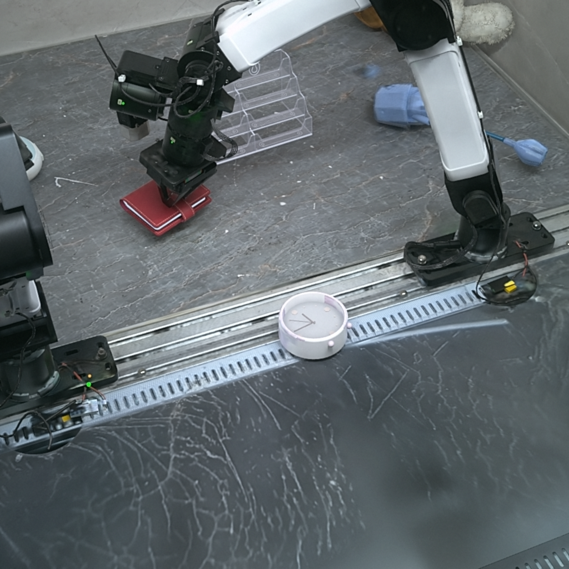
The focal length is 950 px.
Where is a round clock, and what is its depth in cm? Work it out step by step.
Position in the image: (324, 327)
Edge pixels: (278, 325), (352, 325)
Size in the image = 352 - 278 = 74 px
Physical size ≈ 8.9 cm
Depth = focal length × physical size / size in the image = 950 × 8.9 / 74 = 114.3 cm
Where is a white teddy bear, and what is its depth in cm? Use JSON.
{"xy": [484, 21], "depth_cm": 161.6}
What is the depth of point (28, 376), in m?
1.080
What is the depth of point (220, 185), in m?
1.411
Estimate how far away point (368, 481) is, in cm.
104.1
